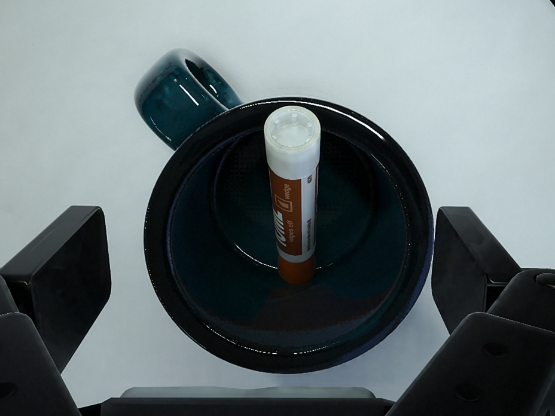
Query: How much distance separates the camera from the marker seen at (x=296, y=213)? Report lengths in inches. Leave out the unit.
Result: 9.0
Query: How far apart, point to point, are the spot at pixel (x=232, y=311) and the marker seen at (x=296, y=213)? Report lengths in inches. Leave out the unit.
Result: 2.0
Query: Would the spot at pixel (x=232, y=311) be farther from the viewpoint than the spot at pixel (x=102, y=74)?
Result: No
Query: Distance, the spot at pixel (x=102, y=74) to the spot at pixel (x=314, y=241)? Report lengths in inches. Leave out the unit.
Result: 5.2
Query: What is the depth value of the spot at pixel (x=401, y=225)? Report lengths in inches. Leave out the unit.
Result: 9.0
